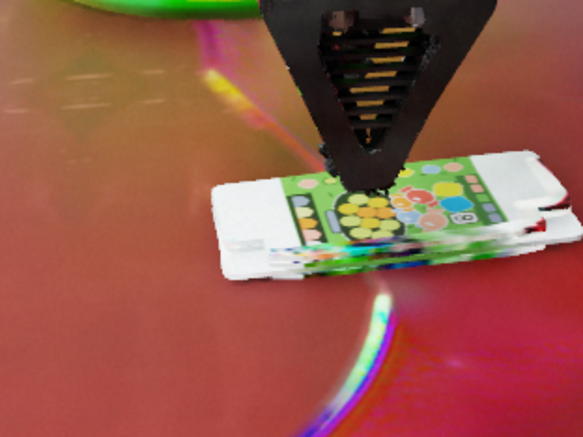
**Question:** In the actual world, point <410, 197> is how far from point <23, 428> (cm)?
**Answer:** 17.4 cm.

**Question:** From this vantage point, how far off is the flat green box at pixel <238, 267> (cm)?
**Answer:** 43.0 cm.

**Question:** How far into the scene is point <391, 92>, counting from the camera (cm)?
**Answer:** 37.0 cm.

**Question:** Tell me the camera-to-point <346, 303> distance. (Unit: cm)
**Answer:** 41.7 cm.

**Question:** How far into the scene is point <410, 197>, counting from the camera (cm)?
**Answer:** 46.2 cm.

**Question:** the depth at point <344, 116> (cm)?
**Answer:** 36.9 cm.

